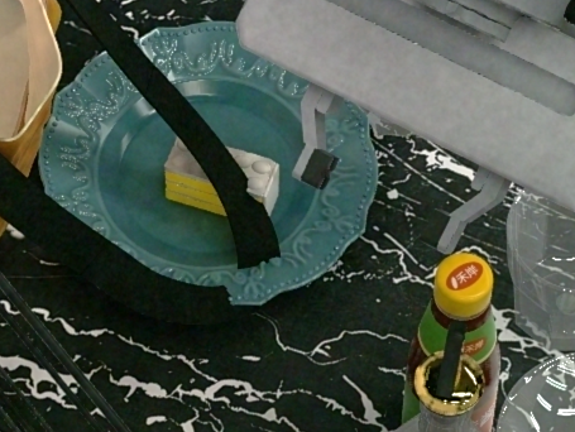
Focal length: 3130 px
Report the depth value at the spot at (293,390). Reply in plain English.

1.85 m from the camera.

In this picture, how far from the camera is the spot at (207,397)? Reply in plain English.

Somewhere near 1.85 m.

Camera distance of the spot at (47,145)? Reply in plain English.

Looks like 1.91 m.

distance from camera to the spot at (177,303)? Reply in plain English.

Depth: 1.82 m.

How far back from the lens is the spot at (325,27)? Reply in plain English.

Close to 1.52 m.

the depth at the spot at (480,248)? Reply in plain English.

1.90 m or so.

